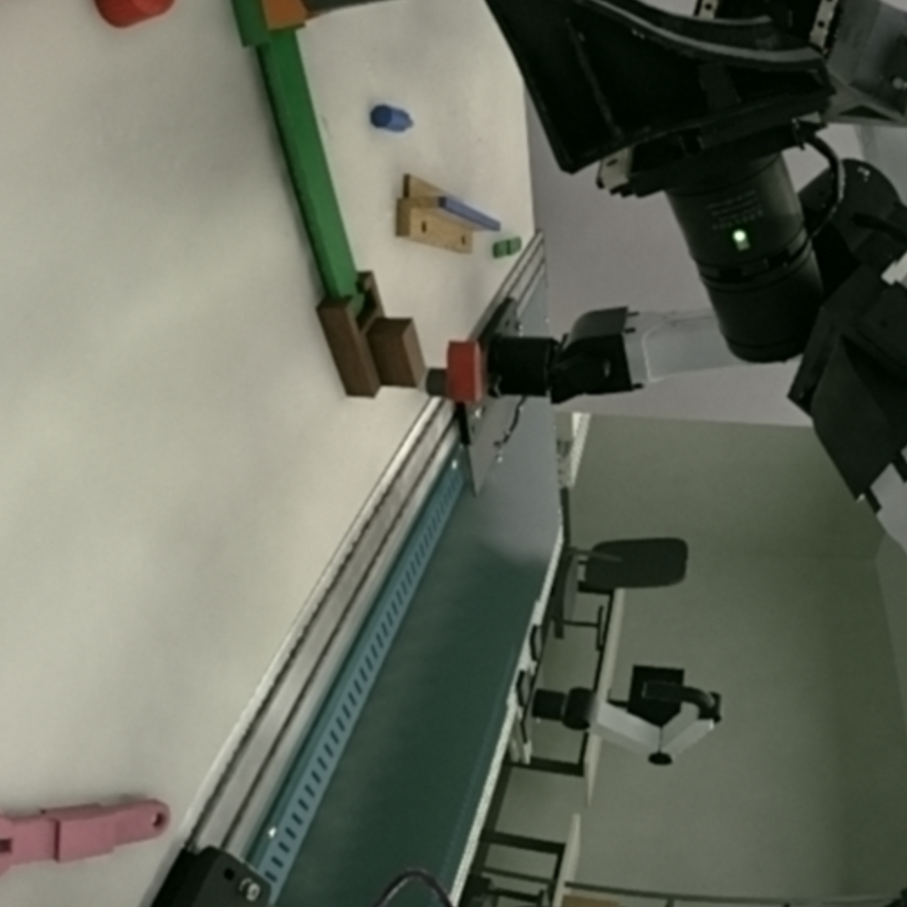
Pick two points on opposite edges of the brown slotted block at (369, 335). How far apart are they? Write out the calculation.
Actual size ≈ 5.2 cm
Edges: (329, 350), (413, 321)
Size in the image = √((413 - 329)² + (350 - 321)²) = 89 px
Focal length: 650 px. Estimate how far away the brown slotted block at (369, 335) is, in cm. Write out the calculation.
Depth = focal length · actual size / size in the image = 650 · 5.2 / 89 = 38.0 cm
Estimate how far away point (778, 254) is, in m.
0.270
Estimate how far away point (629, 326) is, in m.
0.595
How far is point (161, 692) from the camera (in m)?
0.225
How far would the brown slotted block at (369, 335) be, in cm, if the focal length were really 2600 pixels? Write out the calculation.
Depth = focal length · actual size / size in the image = 2600 · 5.2 / 89 = 151.9 cm
